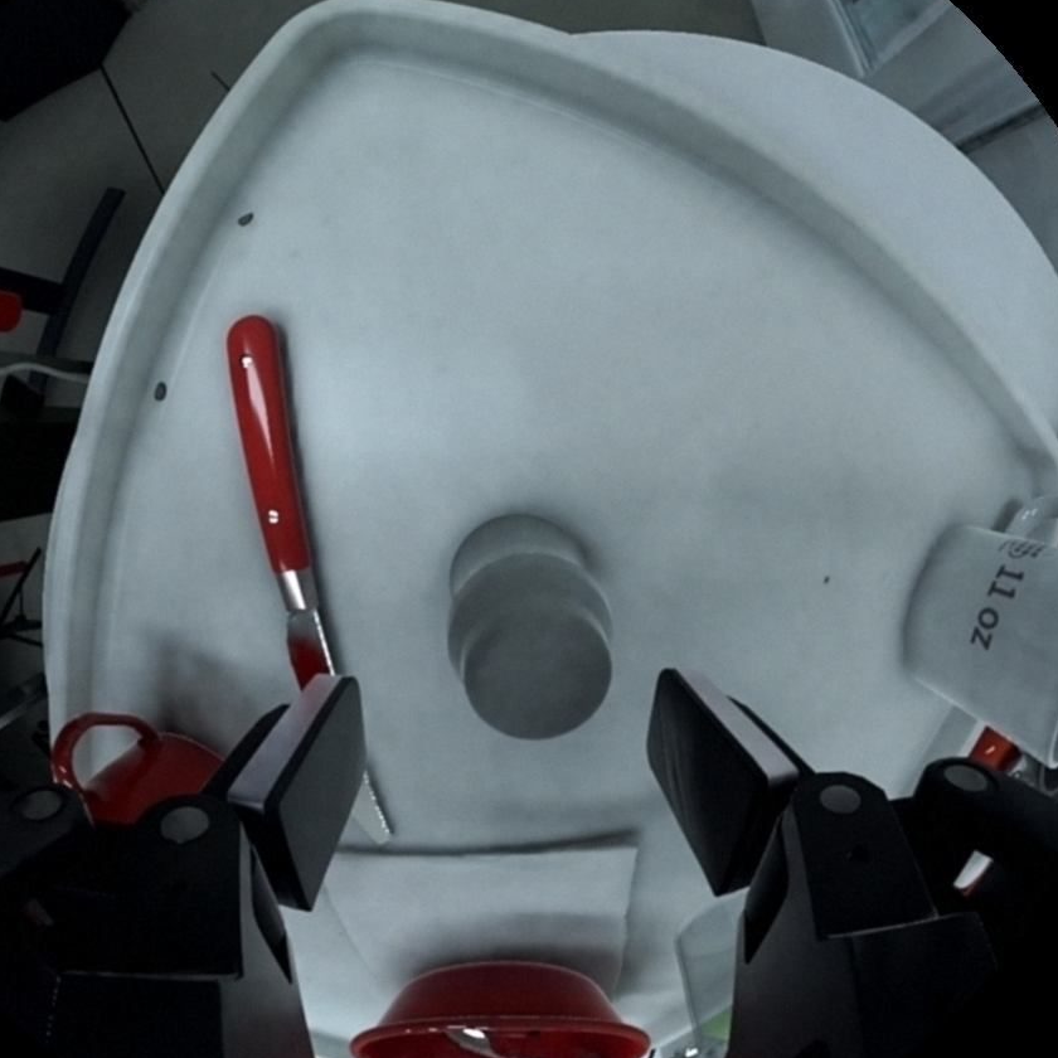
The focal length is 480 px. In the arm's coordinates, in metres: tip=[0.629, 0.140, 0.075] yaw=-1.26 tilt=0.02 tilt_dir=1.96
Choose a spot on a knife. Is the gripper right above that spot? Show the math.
Knife: at (263, 389)
Going straight down, the gripper lands at: (499, 592)
Gap right in the image ≈ -0.073 m
Gap up in the image ≈ 0.067 m
Image right, in the arm's axes = (cos(yaw), sin(yaw)) = (cos(-1.26), sin(-1.26)) = (0.306, -0.952)
Image up, in the arm's axes = (-sin(yaw), cos(yaw)) = (0.952, 0.306)
Move = gap right · image right + gap up · image up = -0.073 · (0.306, -0.952) + 0.067 · (0.952, 0.306) = (0.041, 0.090) m
New position = tip + move = (0.629, 0.140) + (0.041, 0.090) = (0.670, 0.230) m
Length of the move = √(0.041² + 0.090²) = 0.099 m
Lined up (within 0.02 m)? 0.099 ≥ 0.02, so no
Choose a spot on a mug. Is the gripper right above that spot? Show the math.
Mug: at (1009, 619)
Going straight down, the gripper lands at: (499, 592)
Gap right in the image ≈ 0.189 m
Gap up in the image ≈ -0.005 m
Image right, in the arm's axes = (cos(yaw), sin(yaw)) = (cos(-1.26), sin(-1.26)) = (0.306, -0.952)
Image up, in the arm's axes = (-sin(yaw), cos(yaw)) = (0.952, 0.306)
Move = gap right · image right + gap up · image up = 0.189 · (0.306, -0.952) + (-0.005) · (0.952, 0.306) = (0.053, -0.181) m
New position = tip + move = (0.629, 0.140) + (0.053, -0.181) = (0.682, -0.041) m
Length of the move = √(0.053² + (-0.181)²) = 0.189 m
Lined up (within 0.02 m)? 0.189 ≥ 0.02, so no
